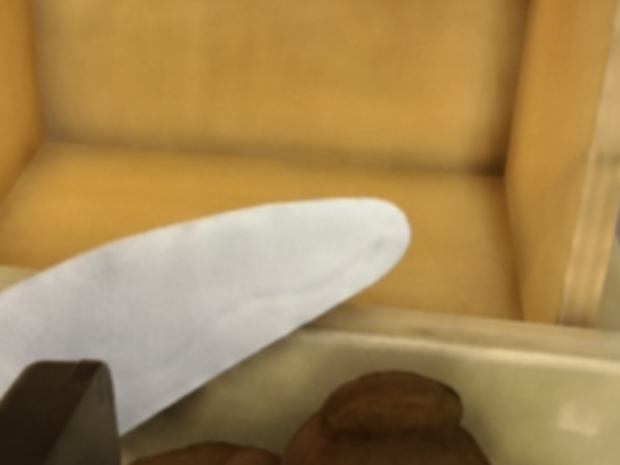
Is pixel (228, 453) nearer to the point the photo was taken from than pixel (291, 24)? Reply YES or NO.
YES.
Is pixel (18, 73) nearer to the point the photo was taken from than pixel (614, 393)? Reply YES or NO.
NO.
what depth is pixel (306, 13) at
Around 231 millimetres.
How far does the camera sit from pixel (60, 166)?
239 millimetres from the camera.
